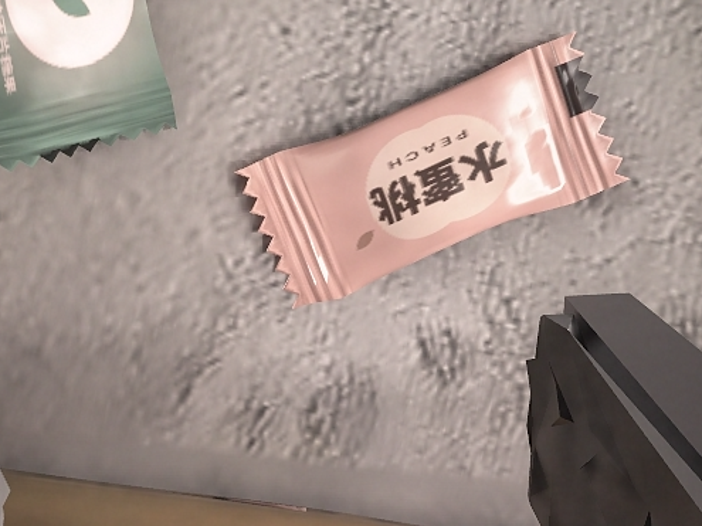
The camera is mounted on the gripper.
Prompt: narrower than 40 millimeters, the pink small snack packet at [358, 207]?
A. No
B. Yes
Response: B. Yes

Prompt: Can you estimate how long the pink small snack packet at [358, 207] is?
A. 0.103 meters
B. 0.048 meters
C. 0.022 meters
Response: B. 0.048 meters

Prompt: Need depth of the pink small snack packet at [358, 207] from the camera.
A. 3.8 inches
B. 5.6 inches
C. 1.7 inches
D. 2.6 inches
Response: B. 5.6 inches

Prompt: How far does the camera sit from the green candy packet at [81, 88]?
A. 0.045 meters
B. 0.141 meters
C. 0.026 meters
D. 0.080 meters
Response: B. 0.141 meters

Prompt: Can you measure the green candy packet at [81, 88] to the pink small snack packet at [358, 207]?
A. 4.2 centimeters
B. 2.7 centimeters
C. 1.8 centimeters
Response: A. 4.2 centimeters

